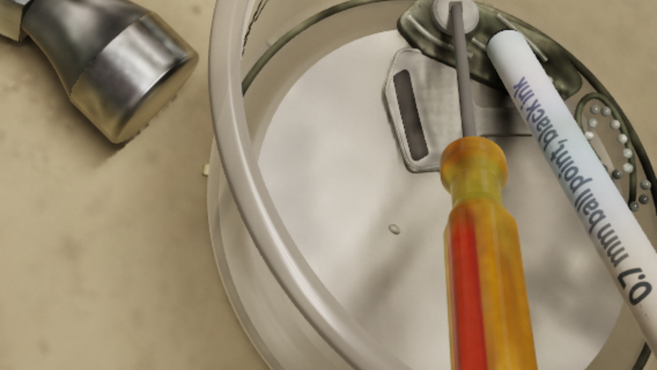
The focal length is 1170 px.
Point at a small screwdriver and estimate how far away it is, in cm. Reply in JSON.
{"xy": [495, 318], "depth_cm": 16.4}
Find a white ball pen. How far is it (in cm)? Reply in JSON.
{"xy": [627, 239], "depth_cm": 19.4}
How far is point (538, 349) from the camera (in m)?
0.232
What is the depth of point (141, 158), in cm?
23.5
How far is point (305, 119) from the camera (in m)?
0.243
